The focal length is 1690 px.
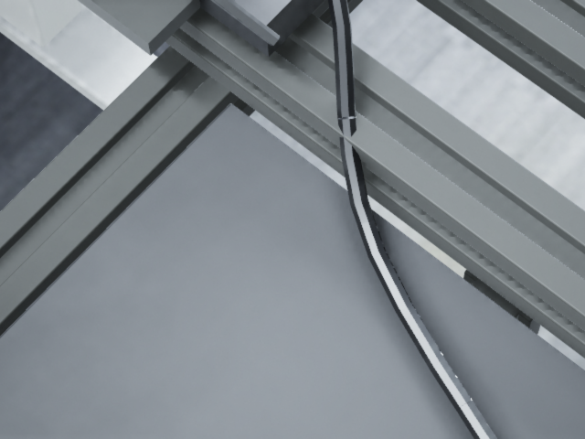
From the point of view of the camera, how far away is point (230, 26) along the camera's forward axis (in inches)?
22.49

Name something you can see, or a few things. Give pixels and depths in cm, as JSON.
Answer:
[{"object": "long thin curved strip", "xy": [473, 413], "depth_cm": 53.7}]

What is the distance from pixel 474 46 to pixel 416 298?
0.92 metres

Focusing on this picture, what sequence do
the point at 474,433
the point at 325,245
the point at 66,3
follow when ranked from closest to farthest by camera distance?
1. the point at 474,433
2. the point at 325,245
3. the point at 66,3

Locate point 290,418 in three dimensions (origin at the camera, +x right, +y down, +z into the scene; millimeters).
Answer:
(-1, 64, 545)

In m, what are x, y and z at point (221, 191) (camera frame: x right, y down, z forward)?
(-0.024, -0.010, 0.580)

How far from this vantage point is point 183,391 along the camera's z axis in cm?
55.0

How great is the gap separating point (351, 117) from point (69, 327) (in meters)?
0.12

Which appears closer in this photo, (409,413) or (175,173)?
(409,413)

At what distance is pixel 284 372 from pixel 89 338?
2.59 inches

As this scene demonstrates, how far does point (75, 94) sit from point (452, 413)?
0.95m

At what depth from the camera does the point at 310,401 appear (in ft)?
1.79

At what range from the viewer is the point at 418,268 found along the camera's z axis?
1.857ft

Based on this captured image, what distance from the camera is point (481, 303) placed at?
1.838ft

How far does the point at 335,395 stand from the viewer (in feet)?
1.80

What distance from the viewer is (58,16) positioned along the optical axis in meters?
1.42

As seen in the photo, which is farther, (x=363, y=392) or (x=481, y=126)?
(x=481, y=126)

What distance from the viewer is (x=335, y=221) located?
0.57 metres
